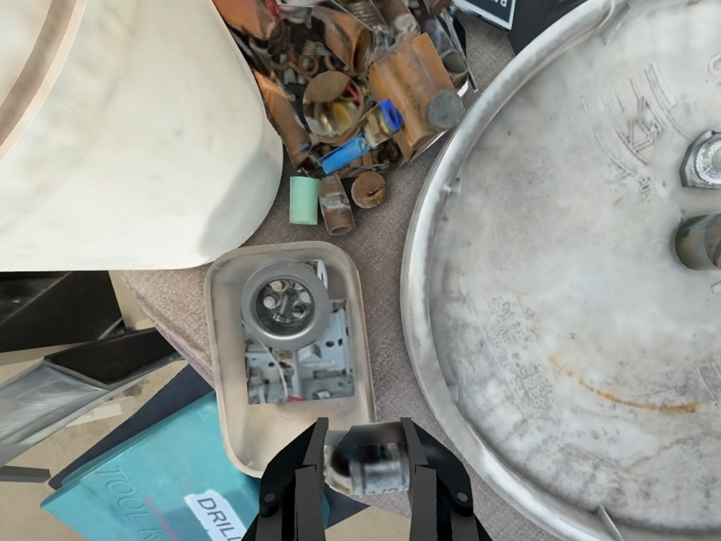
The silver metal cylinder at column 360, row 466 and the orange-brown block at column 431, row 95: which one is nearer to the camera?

silver metal cylinder

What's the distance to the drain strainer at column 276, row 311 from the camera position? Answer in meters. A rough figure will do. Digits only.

0.17

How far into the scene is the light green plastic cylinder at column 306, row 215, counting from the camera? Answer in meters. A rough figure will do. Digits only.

0.18

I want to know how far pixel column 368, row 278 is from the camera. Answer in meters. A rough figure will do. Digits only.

0.20

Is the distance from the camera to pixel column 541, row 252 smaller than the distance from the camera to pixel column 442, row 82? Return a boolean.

false

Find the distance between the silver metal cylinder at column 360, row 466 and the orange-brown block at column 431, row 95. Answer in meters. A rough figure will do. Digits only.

0.22

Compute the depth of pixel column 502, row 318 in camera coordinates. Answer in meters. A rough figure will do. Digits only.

0.19

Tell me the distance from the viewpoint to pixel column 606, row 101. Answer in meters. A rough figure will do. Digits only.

0.17

